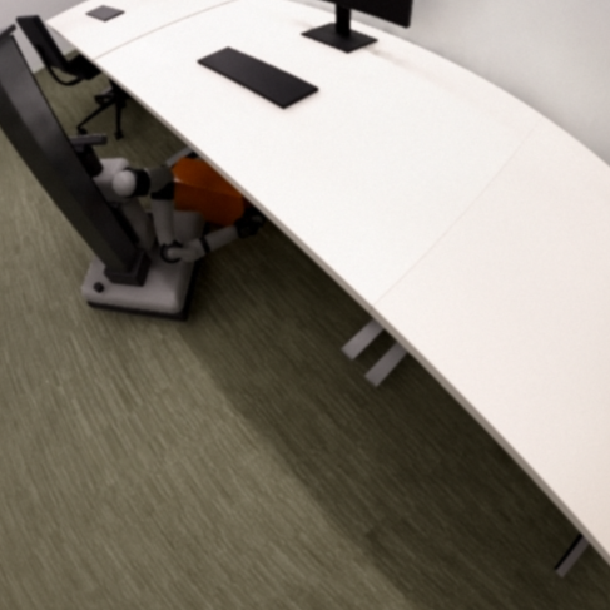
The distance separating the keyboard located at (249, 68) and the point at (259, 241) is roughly 849 millimeters.
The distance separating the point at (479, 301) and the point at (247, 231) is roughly 928 millimeters.
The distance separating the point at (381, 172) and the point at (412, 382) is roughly 913 millimeters.
